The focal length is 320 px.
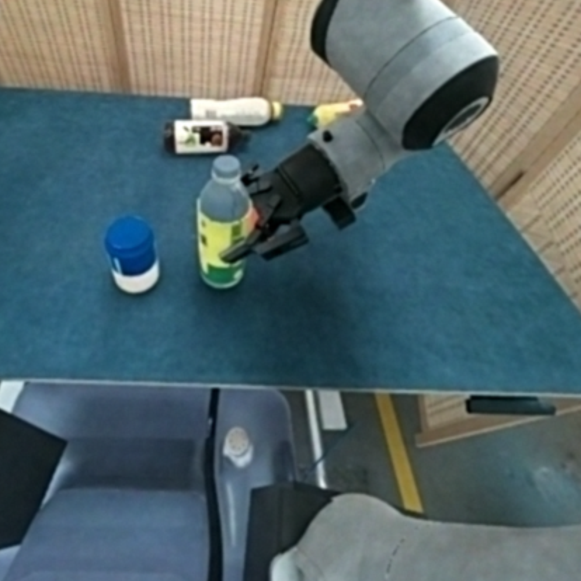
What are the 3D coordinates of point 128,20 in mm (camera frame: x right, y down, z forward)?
(-479, -809, 657)

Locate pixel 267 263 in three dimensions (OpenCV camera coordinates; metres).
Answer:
(-0.055, -0.068, 0.539)

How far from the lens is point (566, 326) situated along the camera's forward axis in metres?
0.637

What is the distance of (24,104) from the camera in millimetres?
549

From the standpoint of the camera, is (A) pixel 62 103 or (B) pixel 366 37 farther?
(A) pixel 62 103

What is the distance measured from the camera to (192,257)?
1.652 feet

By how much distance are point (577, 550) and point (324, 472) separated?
1007 mm

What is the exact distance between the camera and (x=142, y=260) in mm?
383

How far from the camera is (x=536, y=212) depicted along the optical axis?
869 mm

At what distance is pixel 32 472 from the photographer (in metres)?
0.519

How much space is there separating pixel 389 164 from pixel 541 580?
312mm

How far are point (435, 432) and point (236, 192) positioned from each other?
1046mm

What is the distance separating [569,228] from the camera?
0.796 m

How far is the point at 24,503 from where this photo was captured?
20.51 inches

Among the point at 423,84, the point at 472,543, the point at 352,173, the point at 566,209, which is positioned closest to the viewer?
the point at 472,543

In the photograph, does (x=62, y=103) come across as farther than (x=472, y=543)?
Yes

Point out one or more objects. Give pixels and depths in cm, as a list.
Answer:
- dark brown bottle (214,138): 58.7 cm

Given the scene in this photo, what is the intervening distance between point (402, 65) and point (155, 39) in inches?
36.20
